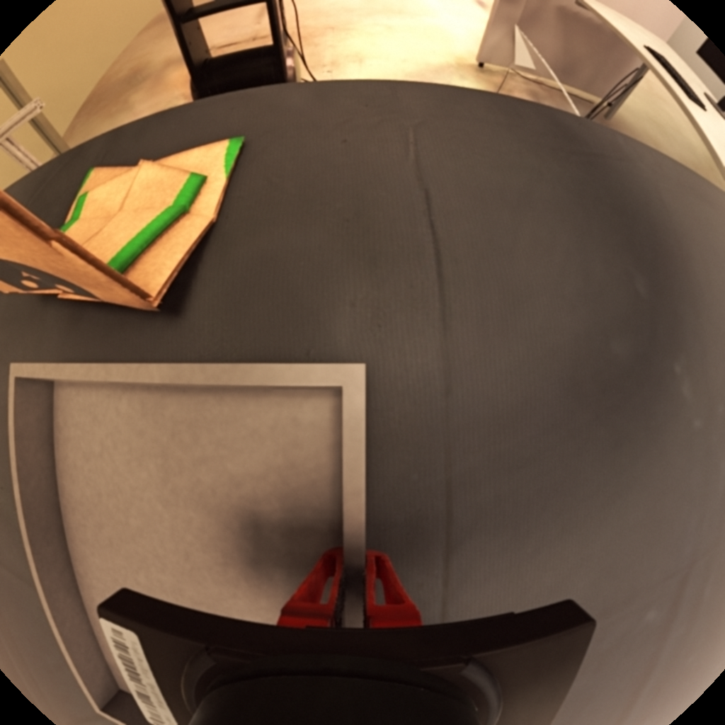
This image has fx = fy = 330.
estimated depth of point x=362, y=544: 10.6 centimeters
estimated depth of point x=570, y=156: 19.5 centimeters
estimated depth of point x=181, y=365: 11.4 centimeters
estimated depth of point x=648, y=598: 14.3 centimeters
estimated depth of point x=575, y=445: 16.2 centimeters
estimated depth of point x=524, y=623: 4.6 centimeters
